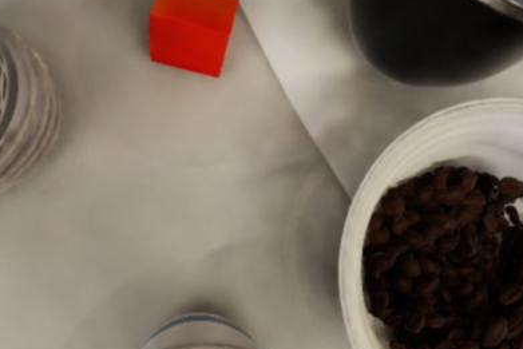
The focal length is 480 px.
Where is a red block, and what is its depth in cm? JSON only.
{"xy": [183, 26], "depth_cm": 23.4}
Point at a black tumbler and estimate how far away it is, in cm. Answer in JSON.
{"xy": [479, 32], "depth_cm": 17.7}
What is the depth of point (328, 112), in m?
0.266
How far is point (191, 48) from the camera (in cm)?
24.5
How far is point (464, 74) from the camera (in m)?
0.210
